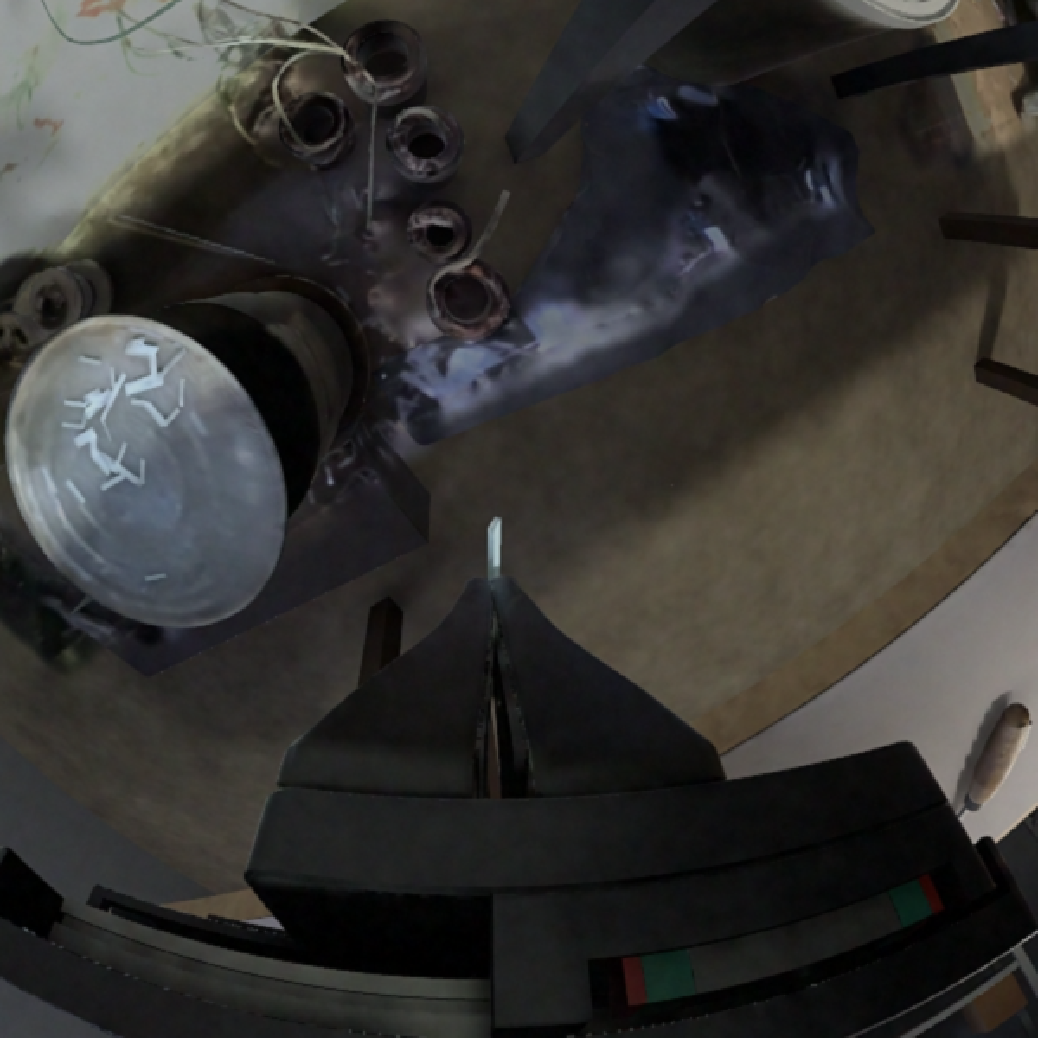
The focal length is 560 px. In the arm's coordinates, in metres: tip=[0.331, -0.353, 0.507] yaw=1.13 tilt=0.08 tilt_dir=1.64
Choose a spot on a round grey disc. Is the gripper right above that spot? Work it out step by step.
Round grey disc: pixel (205, 492)
Where the gripper would land: (450, 318)
Error right in the image ≈ -0.215 m
Error up in the image ≈ -0.102 m
Image right, in the arm's axes = (cos(yaw), sin(yaw)) = (cos(1.13), sin(1.13)) = (0.427, 0.904)
Image up, in the arm's axes = (-sin(yaw), cos(yaw)) = (-0.904, 0.427)
Move = error right * image right + error up * image up = -0.215 * (0.427, 0.904) + (-0.102) * (-0.904, 0.427) = (0.000, -0.238) m
Target = tip + move = (0.331, -0.353) + (0.000, -0.238) = (0.331, -0.591) m
Length of the move = sqrt(0.000^2 + (-0.238)^2) = 0.238 m
Lined up (within 0.02 m)? 0.238 >= 0.02, so no
